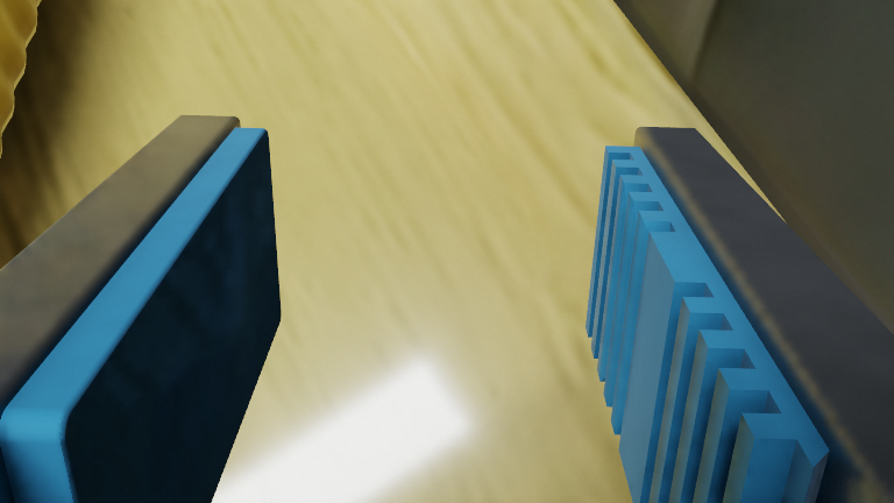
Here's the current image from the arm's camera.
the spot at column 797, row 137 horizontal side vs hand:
right
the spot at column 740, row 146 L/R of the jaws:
right
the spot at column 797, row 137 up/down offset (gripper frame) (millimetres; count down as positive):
29
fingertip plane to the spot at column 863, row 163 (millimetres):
104
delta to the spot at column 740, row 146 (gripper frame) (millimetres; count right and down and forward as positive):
81, 38, 146
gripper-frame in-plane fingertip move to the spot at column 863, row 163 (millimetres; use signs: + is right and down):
95, 29
